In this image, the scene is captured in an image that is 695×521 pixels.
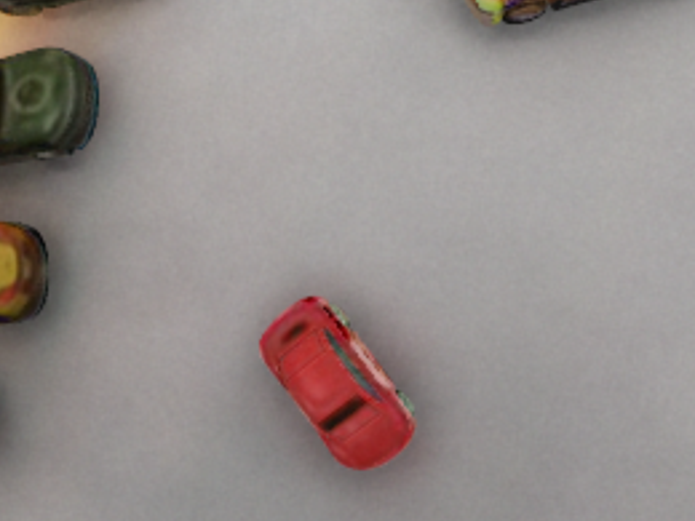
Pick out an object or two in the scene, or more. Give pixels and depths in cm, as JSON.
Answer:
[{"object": "red toy car", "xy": [311, 348], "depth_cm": 15.0}]

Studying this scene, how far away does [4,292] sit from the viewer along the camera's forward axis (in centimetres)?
17.6

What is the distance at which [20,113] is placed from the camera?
6.74 inches

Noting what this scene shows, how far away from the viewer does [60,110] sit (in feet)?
0.56

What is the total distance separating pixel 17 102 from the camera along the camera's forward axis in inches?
6.74

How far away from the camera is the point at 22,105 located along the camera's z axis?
6.74 inches
